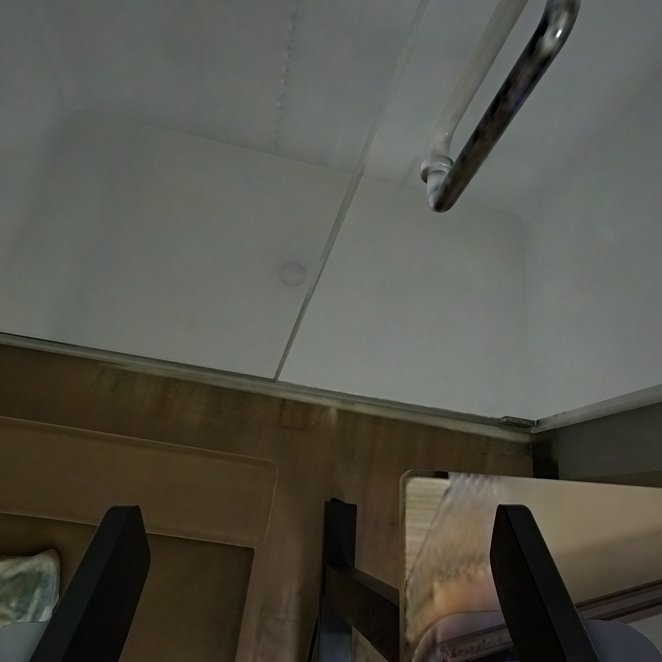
I want to know how far pixel <528, 486> is from the camera. In centimetres, please. A rough figure will do. Answer in a sentence.
From where the picture was taken, pixel <528, 486> is about 59 cm away.

What is the distance between the camera and pixel <466, 521>, in centimetres? A rough figure will do. Answer in a sentence.
The picture puts pixel <466, 521> at a depth of 56 cm.

Compute the depth of pixel <343, 647> in camera coordinates. In centimetres, please. A rough figure will do. Answer in a sentence.
Seen from the camera, pixel <343, 647> lies at a depth of 107 cm.

Give me the depth of pixel <74, 622>. In centimetres, please. A rough figure will do. Answer in a sentence.
The camera sees pixel <74, 622> at a depth of 9 cm.

What depth would a depth sensor at the camera report for pixel <622, 461>, in centimetres? A rough figure will do. Answer in a sentence.
Pixel <622, 461> lies at roughly 111 cm from the camera.

How distant is pixel <474, 433> from pixel <343, 647>, in centimetres? A rough figure will do. Answer in a sentence.
A straight line from pixel <343, 647> to pixel <474, 433> would be 66 cm long.

